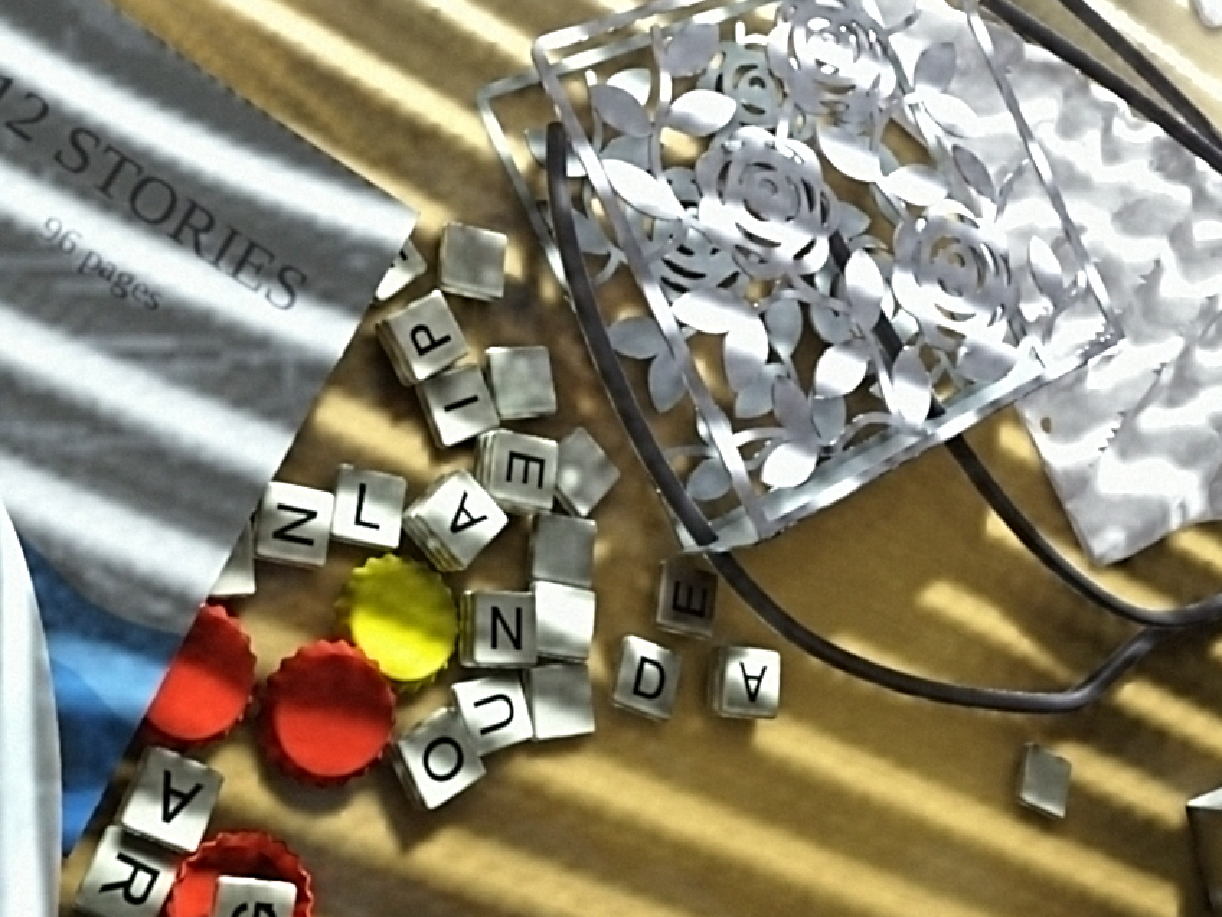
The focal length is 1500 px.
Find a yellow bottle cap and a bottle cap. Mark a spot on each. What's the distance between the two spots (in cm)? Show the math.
Yellow bottle cap: at (405, 625), depth ~ 37.3 cm
Bottle cap: at (342, 714), depth ~ 35.8 cm
Offset across the image ~ 2.4 cm
Depth offset = 37.3 - 35.8 = 1.5 cm
Straight-line distance = sqrt(offset across the image**2 + depth offset**2) = sqrt(2.4**2 + 1.5**2) = 2.8 cm
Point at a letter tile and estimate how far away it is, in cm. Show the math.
Location: (118, 888)
Edges: (89, 863), (164, 900)
Size in pixels = sqrt((164 - 89)**2 + (900 - 863)**2) = 84 px
Physical size ~ 1.9 cm
Depth = focal length * physical size / size in pixels = 1500 * 1.9 / 84 = 33.9 cm
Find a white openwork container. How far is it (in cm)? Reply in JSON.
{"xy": [1002, 374], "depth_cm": 43.5}
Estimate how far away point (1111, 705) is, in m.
0.492
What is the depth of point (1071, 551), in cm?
49.7
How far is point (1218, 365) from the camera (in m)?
0.543
